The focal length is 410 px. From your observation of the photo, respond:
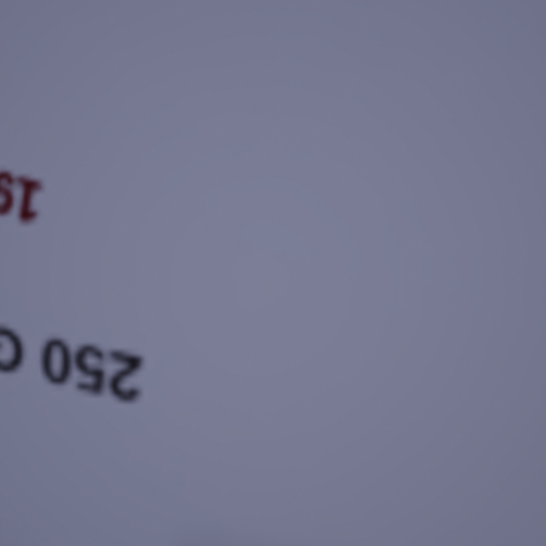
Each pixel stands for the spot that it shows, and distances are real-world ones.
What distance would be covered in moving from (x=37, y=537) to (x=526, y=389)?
0.098 meters

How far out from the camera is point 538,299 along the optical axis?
6.5 cm

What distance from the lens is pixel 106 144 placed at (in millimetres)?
80

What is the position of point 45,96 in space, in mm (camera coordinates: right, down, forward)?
(-47, -36, 82)

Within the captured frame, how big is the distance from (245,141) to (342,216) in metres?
0.022

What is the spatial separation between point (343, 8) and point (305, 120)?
0.020m

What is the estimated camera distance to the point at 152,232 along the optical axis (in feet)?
0.254

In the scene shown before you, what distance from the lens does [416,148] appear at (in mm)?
69

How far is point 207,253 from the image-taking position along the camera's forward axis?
0.247 feet

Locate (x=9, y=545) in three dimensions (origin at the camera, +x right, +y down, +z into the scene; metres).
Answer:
(-0.056, 0.058, 0.082)

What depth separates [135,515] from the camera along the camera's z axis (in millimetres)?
77

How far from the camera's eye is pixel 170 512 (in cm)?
7.6

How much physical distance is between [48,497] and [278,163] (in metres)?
0.081

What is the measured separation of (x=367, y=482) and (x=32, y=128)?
0.308 ft

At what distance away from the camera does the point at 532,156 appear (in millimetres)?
66

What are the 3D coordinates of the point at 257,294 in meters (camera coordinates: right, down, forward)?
(-0.003, 0.004, 0.074)

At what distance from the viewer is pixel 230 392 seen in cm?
7.4

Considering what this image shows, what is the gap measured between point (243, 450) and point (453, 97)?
7.0cm
